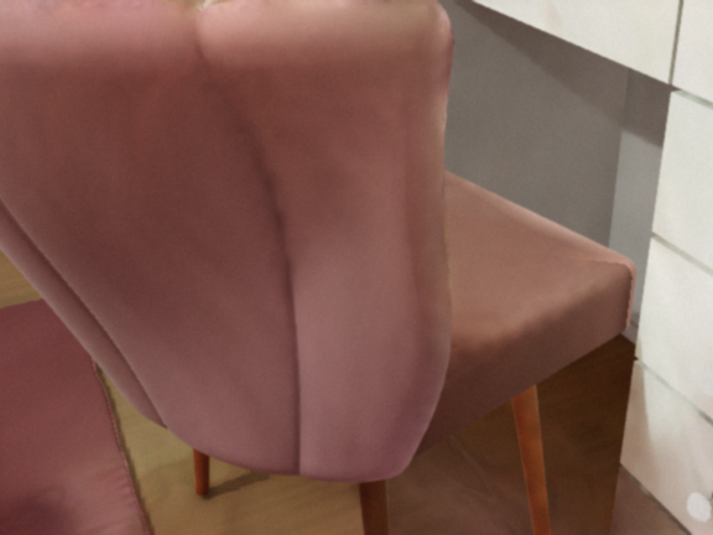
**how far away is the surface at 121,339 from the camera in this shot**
Approx. 70.0 centimeters.

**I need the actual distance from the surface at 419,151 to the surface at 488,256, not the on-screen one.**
Approx. 38.0 centimeters.

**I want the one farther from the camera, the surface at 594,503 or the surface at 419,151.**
The surface at 594,503.

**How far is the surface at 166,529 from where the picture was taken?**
Approx. 118.8 centimeters.

